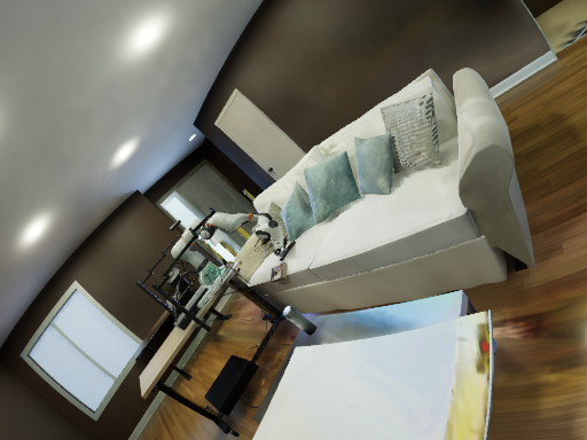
Query: Please report the distance between the lens and the teal pillow seen at x=380, y=182. Answer in m.
Result: 1.39 m
Query: Estimate, in the real 3D scene, the distance from the patterned pillow seen at x=415, y=143 to point x=406, y=188. Answer in m.
Result: 0.23 m
Query: How far does the patterned pillow seen at x=415, y=143 lie from the point of view of this shot in m?
Result: 1.18 m
Query: Let me check the distance from the teal pillow seen at x=380, y=182 to point x=406, y=219. Answer in m.
Result: 0.39 m
Query: Point x=321, y=238 is how far from point x=330, y=122 in m?
Result: 1.91 m
Query: Measure the straight-line distance from point x=323, y=109 to point x=304, y=118. Answer in m.
Result: 0.31 m
Query: Compute the depth of point x=406, y=188 in camera coordinates. Answer in m.
Result: 1.26 m
